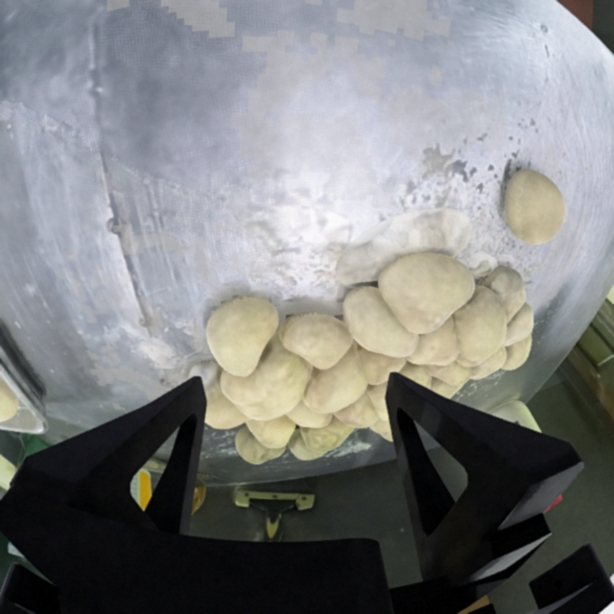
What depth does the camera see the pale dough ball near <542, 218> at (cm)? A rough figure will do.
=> 19 centimetres
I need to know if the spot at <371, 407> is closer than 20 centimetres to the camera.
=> no
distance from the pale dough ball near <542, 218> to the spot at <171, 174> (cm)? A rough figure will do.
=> 28 centimetres
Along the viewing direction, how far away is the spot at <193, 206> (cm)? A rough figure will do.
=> 18 centimetres
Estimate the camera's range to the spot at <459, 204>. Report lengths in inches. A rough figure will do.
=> 9 inches
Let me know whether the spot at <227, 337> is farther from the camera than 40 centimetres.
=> no
